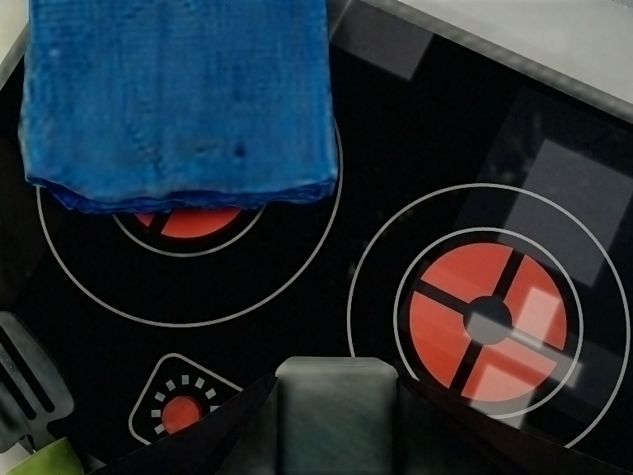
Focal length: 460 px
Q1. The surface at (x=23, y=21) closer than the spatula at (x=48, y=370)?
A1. nope

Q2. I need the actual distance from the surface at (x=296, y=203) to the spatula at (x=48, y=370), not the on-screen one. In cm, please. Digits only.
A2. 9.4

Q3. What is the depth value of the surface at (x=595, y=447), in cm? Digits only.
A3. 14.5

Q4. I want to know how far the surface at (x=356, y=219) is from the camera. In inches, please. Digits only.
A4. 6.2

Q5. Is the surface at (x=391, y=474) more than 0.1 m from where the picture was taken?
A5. nope

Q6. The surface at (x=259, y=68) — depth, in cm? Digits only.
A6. 15.8

